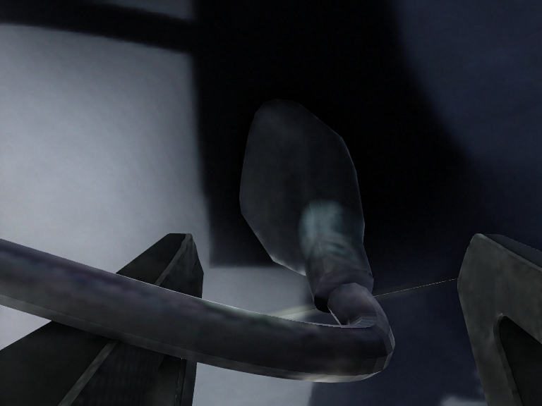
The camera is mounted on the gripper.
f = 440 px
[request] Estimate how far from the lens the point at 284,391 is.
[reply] ~137 mm.
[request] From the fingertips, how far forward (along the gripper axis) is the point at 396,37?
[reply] ~24 mm.
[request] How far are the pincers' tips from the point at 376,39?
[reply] ~43 mm.
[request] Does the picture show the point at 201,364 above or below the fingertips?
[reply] Below.
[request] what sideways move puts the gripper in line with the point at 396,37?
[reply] Right by 13 mm.
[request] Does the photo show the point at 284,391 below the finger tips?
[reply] Yes.
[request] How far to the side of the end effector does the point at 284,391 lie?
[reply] Left by 7 mm.
